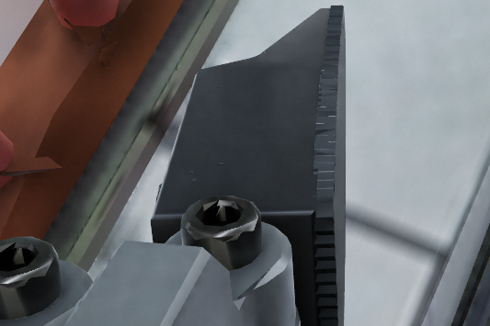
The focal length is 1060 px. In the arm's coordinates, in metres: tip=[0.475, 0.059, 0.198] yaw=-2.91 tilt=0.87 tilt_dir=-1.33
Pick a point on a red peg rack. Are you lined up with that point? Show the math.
Red peg rack: at (93, 56)
Spot straight below the gripper: (407, 305)
Error right in the image: about -0.082 m
Error up in the image: about 0.061 m
Image right, in the arm's axes = (cos(yaw), sin(yaw)) = (cos(-2.91), sin(-2.91)) = (-0.973, -0.230)
Image up, in the arm's axes = (-sin(yaw), cos(yaw)) = (0.230, -0.973)
Move = error right * image right + error up * image up = -0.082 * (-0.973, -0.230) + 0.061 * (0.230, -0.973) = (0.094, -0.040) m
Goal = tip + move = (0.475, 0.059) + (0.094, -0.040) = (0.569, 0.019) m
Length of the move = sqrt(0.094^2 + (-0.040)^2) = 0.102 m
Lined up (within 0.02 m)? 0.102 >= 0.02, so no
